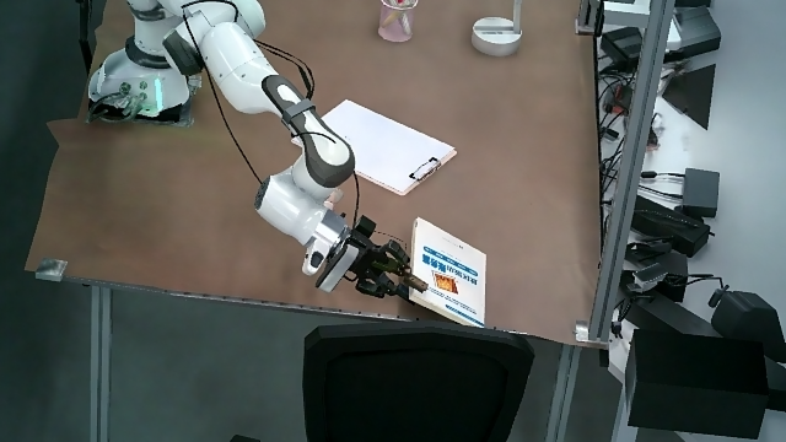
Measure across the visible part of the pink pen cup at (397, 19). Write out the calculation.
Real size ≈ 7.5 cm
Edge pixels: (380, 18), (412, 21)
Apparent size = sqrt((412 - 380)^2 + (21 - 18)^2) = 32 px
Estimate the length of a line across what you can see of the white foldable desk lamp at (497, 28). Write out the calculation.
Real size ≈ 11.1 cm
Edge pixels: (473, 28), (519, 28)
Apparent size = 519 - 473 = 46 px
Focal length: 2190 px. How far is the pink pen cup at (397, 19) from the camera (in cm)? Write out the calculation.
Depth = focal length * real size / apparent size = 2190 * 7.5 / 32 = 513.3 cm
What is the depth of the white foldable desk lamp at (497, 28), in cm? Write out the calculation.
Depth = focal length * real size / apparent size = 2190 * 11.1 / 46 = 528.5 cm
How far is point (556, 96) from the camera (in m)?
5.125
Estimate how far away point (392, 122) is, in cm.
497.0
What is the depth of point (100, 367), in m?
4.705
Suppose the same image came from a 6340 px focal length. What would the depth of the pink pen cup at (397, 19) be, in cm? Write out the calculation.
Depth = focal length * real size / apparent size = 6340 * 7.5 / 32 = 1485.9 cm
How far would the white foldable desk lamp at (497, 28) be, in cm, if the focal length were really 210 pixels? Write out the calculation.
Depth = focal length * real size / apparent size = 210 * 11.1 / 46 = 50.7 cm
